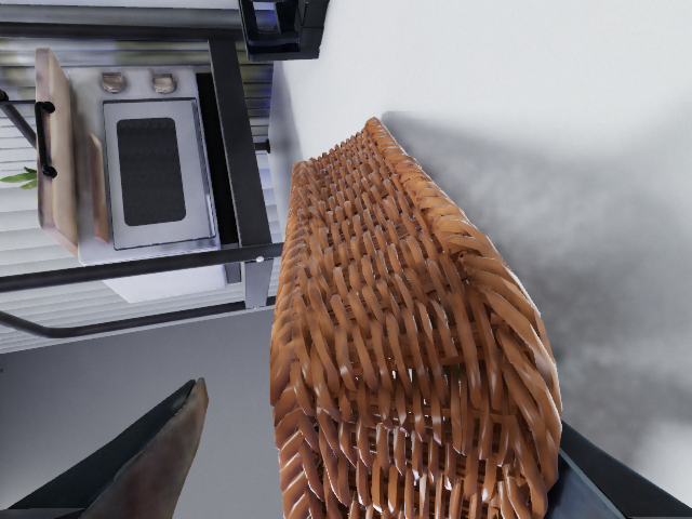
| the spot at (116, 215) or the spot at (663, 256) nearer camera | spot at (663, 256) |
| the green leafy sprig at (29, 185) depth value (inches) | 23.2 |
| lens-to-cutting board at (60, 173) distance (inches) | 21.5 |
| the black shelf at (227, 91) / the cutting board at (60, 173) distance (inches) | 10.0 |
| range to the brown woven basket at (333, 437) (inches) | 4.6 |
